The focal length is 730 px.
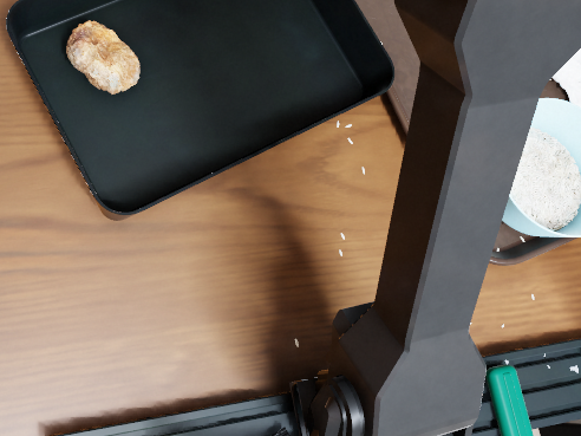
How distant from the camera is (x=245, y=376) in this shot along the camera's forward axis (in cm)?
54.9

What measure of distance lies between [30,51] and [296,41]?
225mm

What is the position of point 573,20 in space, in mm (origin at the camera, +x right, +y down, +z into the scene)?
(105, -75, 287)

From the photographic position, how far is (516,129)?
319 mm

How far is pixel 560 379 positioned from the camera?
2.029 ft

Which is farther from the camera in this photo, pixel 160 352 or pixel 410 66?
pixel 410 66

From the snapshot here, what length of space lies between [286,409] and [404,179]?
0.25 metres

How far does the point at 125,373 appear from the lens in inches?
20.51

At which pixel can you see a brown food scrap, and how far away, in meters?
(100,70), 0.542 meters

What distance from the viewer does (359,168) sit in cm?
62.3

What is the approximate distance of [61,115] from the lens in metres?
0.55

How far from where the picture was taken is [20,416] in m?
0.49

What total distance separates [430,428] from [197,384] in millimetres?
187

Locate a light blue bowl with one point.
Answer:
[560,116]

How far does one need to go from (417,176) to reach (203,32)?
0.32 metres

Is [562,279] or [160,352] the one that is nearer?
[160,352]

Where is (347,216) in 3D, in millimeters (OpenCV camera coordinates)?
(45, -1, 608)

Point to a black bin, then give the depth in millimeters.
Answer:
[237, 6], 618 millimeters

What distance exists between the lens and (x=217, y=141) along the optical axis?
0.58m
